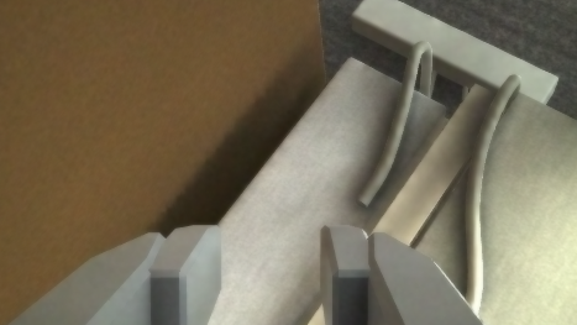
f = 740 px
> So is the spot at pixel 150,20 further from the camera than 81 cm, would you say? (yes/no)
No.
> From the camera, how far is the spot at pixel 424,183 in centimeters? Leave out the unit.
43.4
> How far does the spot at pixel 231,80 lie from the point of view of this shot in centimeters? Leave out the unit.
46.4
